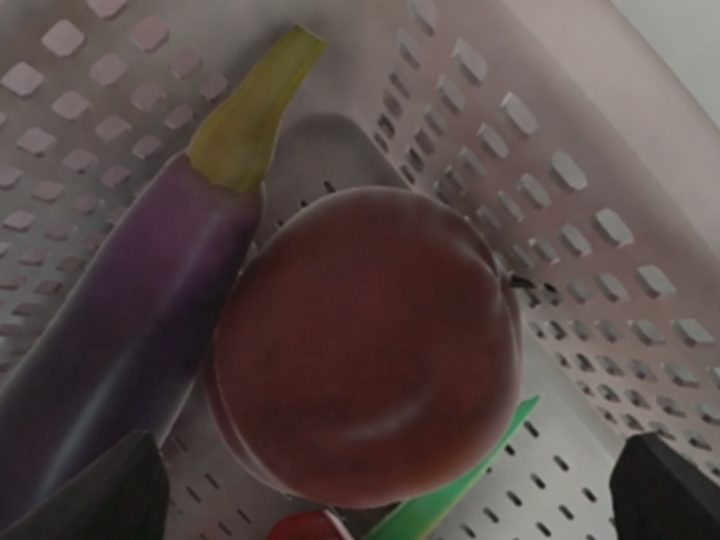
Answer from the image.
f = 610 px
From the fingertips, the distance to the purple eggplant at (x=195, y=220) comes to 6 cm.
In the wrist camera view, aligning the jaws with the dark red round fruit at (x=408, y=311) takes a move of 0 cm to the right and 2 cm up.
